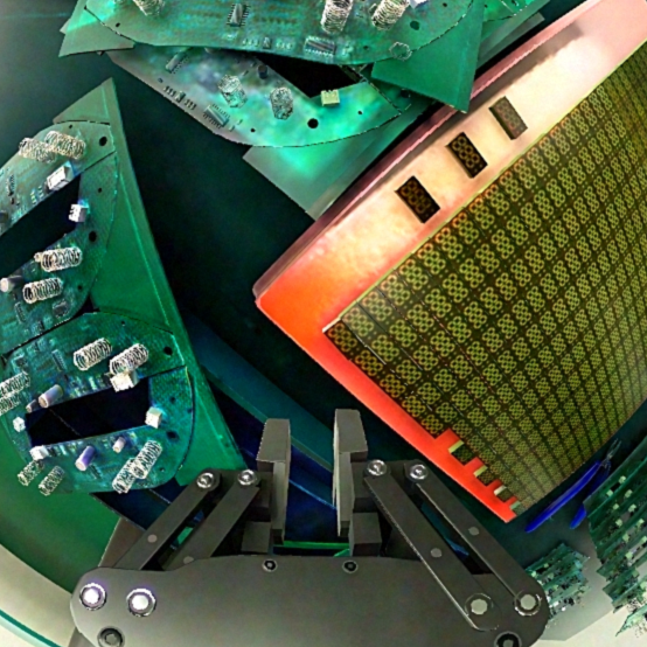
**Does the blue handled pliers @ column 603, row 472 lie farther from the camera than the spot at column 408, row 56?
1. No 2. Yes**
2. Yes

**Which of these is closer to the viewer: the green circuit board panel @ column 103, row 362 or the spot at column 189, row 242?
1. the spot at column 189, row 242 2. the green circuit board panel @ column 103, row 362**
2. the green circuit board panel @ column 103, row 362

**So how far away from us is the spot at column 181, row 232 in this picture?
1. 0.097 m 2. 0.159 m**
2. 0.159 m

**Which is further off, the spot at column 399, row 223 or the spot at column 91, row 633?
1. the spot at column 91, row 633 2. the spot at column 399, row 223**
2. the spot at column 399, row 223

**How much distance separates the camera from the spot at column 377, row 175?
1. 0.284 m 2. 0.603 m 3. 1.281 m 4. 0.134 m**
4. 0.134 m

